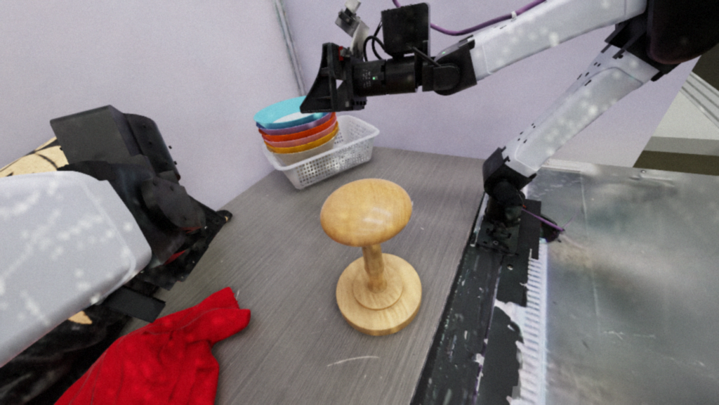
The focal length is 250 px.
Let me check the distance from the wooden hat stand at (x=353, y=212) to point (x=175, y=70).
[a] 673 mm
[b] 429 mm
a
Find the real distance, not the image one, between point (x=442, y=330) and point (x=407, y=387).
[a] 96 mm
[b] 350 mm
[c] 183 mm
a
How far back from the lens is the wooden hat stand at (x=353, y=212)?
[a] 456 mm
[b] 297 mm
b
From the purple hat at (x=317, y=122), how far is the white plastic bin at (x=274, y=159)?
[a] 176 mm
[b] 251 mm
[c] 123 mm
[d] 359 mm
a
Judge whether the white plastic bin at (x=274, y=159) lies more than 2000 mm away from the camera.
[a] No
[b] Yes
a
